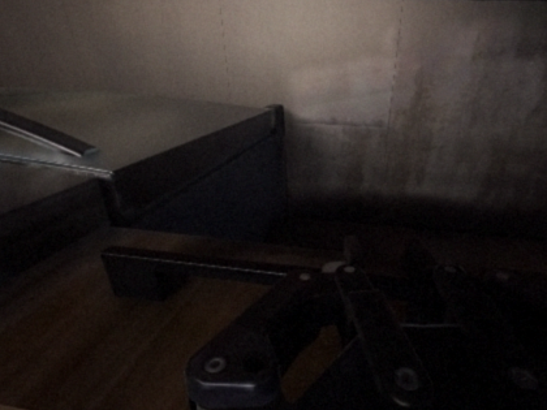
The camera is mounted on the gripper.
How far does the point at (483, 218) lie from the point of view of this shot? Answer in a sentence.
The depth at the point at (483, 218) is 80 cm.
How far does the point at (401, 288) lie from the point of view of this shot? Answer in a sentence.
The depth at the point at (401, 288) is 15 cm.
How far does the point at (529, 311) lie from the point of view of this shot? Answer in a sentence.
The depth at the point at (529, 311) is 10 cm.
How far does the point at (541, 150) lie from the point of view of this shot? Answer in a sentence.
The depth at the point at (541, 150) is 68 cm.
